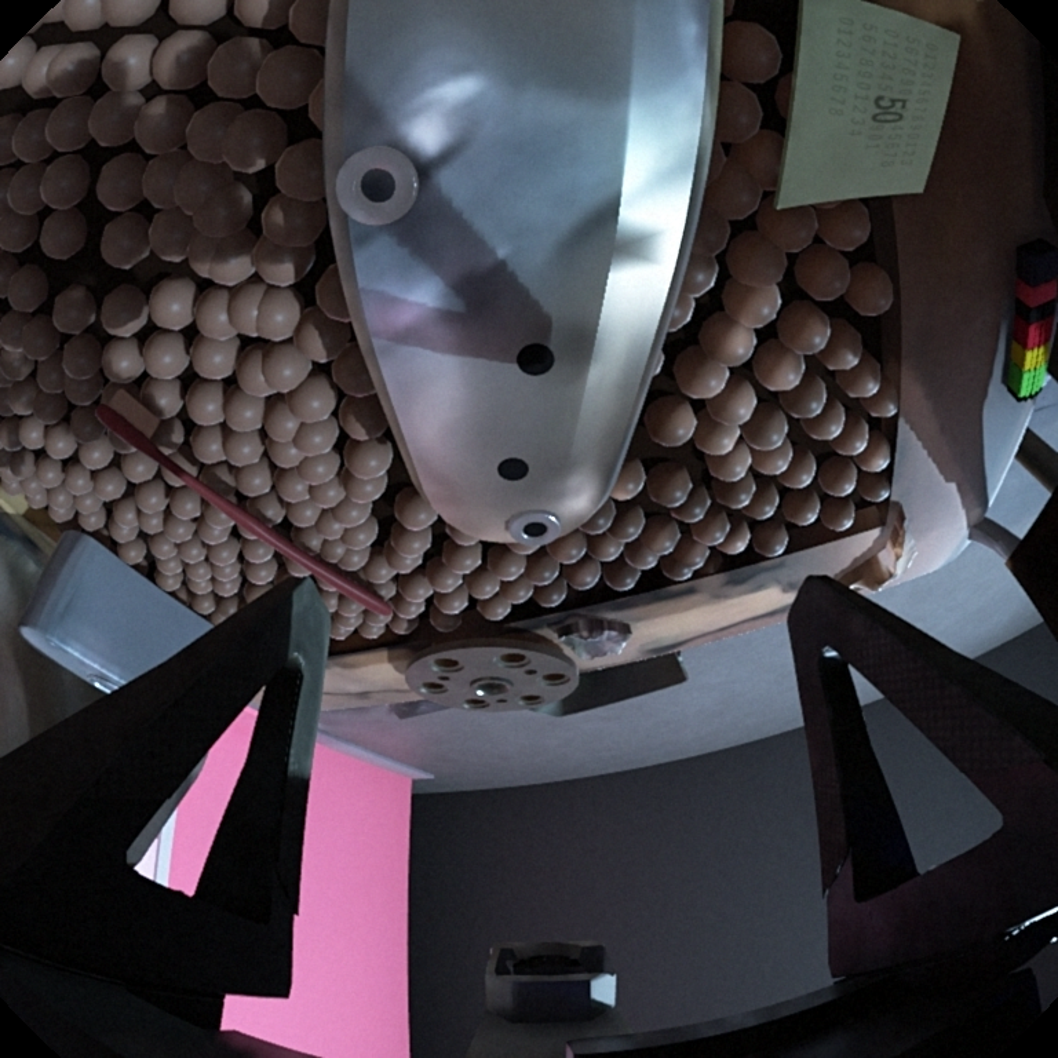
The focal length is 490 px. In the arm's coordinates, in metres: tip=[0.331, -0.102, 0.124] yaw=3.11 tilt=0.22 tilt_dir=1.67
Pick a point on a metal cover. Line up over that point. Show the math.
Metal cover: pixel (509, 324)
Where the gripper would land: (549, 417)
Gap right in the picture ~ -0.010 m
Gap up in the picture ~ 0.027 m
Picture right, in the arm's axes = (cos(yaw), sin(yaw)) = (cos(3.11), sin(3.11)) = (-1.000, 0.032)
Picture up, in the arm's axes = (-sin(yaw), cos(yaw)) = (-0.032, -1.000)
Move = gap right * picture right + gap up * picture up = -0.010 * (-1.000, 0.032) + 0.027 * (-0.032, -1.000) = (0.009, -0.027) m
Goal = tip + move = (0.331, -0.102) + (0.009, -0.027) = (0.340, -0.129) m
Length of the move = sqrt(0.009**2 + (-0.027)**2) = 0.028 m
Lined up already (within 0.02 m)? 0.028 >= 0.02, so no
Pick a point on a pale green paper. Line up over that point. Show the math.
Pale green paper: pixel (832, 138)
Where the gripper would land: (549, 417)
Gap right in the picture ~ 0.078 m
Gap up in the picture ~ 0.081 m
Picture right, in the arm's axes = (cos(yaw), sin(yaw)) = (cos(3.11), sin(3.11)) = (-1.000, 0.032)
Picture up, in the arm's axes = (-sin(yaw), cos(yaw)) = (-0.032, -1.000)
Move = gap right * picture right + gap up * picture up = 0.078 * (-1.000, 0.032) + 0.081 * (-0.032, -1.000) = (-0.081, -0.079) m
Goal = tip + move = (0.331, -0.102) + (-0.081, -0.079) = (0.250, -0.181) m
Length of the move = sqrt((-0.081)**2 + (-0.079)**2) = 0.113 m
Lined up already (within 0.02 m)? 0.113 >= 0.02, so no
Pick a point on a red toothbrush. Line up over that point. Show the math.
Red toothbrush: pixel (128, 423)
Where the gripper would land: (549, 417)
Gap right in the picture ~ -0.155 m
Gap up in the picture ~ -0.003 m
Picture right, in the arm's axes = (cos(yaw), sin(yaw)) = (cos(3.11), sin(3.11)) = (-1.000, 0.032)
Picture up, in the arm's axes = (-sin(yaw), cos(yaw)) = (-0.032, -1.000)
Move = gap right * picture right + gap up * picture up = -0.155 * (-1.000, 0.032) + (-0.003) * (-0.032, -1.000) = (0.155, -0.002) m
Goal = tip + move = (0.331, -0.102) + (0.155, -0.002) = (0.486, -0.104) m
Length of the move = sqrt(0.155**2 + (-0.002)**2) = 0.155 m
Lined up already (within 0.02 m)? 0.155 >= 0.02, so no
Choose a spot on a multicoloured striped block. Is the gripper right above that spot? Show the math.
Multicoloured striped block: pixel (1024, 351)
Where the gripper would land: (549, 417)
Gap right in the picture ~ 0.203 m
Gap up in the picture ~ 0.033 m
Picture right, in the arm's axes = (cos(yaw), sin(yaw)) = (cos(3.11), sin(3.11)) = (-1.000, 0.032)
Picture up, in the arm's axes = (-sin(yaw), cos(yaw)) = (-0.032, -1.000)
Move = gap right * picture right + gap up * picture up = 0.203 * (-1.000, 0.032) + 0.033 * (-0.032, -1.000) = (-0.204, -0.027) m
Goal = tip + move = (0.331, -0.102) + (-0.204, -0.027) = (0.127, -0.129) m
Length of the move = sqrt((-0.204)**2 + (-0.027)**2) = 0.206 m
Lined up (within 0.02 m)? 0.206 >= 0.02, so no
